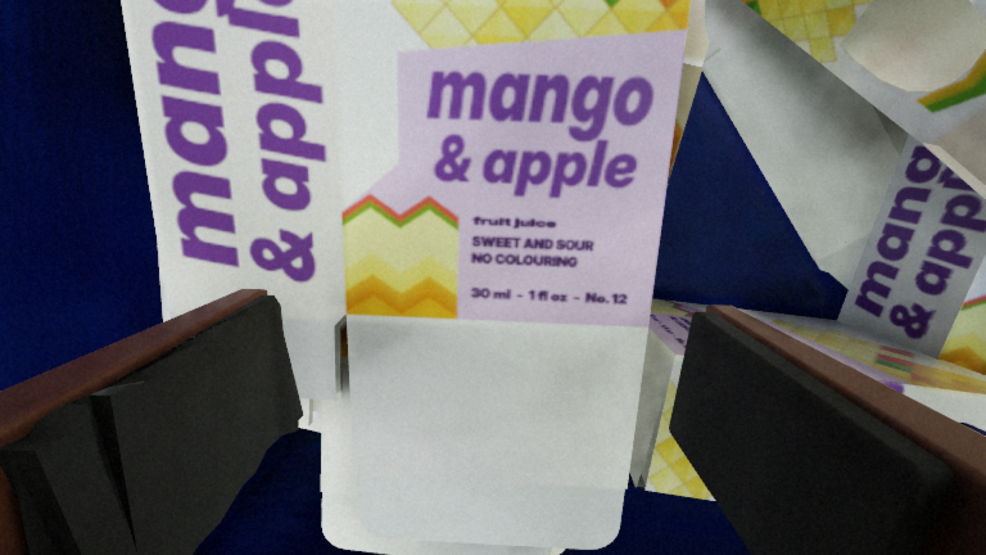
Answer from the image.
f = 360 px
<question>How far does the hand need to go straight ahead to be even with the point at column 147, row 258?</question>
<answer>0.054 m</answer>
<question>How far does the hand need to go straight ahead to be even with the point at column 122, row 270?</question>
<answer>0.046 m</answer>
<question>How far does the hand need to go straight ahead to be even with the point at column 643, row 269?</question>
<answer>0.013 m</answer>
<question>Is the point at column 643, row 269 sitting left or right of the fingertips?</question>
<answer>Right</answer>
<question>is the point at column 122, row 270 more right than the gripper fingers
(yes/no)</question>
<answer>No</answer>
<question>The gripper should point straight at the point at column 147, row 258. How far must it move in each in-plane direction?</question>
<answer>Left: 0.110 m; up: 0.007 m</answer>
